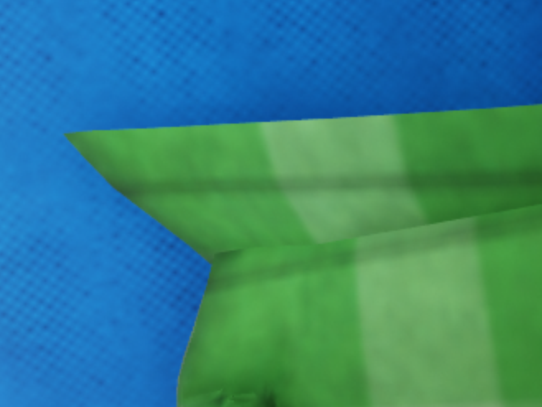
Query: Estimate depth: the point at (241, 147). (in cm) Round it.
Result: The point at (241, 147) sits about 12 cm away.
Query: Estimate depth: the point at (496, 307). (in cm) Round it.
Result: The point at (496, 307) sits about 11 cm away.
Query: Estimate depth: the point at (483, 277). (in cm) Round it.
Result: The point at (483, 277) sits about 11 cm away.
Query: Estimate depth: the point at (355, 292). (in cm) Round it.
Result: The point at (355, 292) sits about 12 cm away.
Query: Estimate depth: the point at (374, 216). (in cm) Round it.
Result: The point at (374, 216) sits about 12 cm away.
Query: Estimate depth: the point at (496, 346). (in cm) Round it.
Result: The point at (496, 346) sits about 11 cm away.
